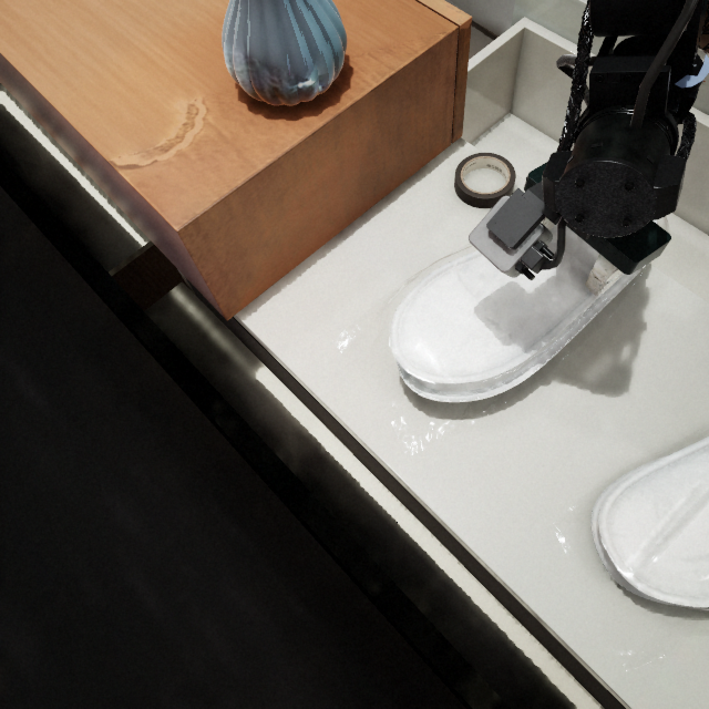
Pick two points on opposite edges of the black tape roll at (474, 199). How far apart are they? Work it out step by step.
Actual span ~ 6.2 cm
Edge pixels: (454, 180), (515, 180)
Apparent span = 515 - 454 = 61 px
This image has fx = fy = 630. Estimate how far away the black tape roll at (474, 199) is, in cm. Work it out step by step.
Depth = focal length * actual span / apparent span = 630 * 6.2 / 61 = 64.0 cm
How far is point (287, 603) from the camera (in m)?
1.080
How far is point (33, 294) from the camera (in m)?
1.417
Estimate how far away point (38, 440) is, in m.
1.257
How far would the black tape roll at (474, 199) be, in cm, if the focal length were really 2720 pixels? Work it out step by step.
Depth = focal length * actual span / apparent span = 2720 * 6.2 / 61 = 276.5 cm
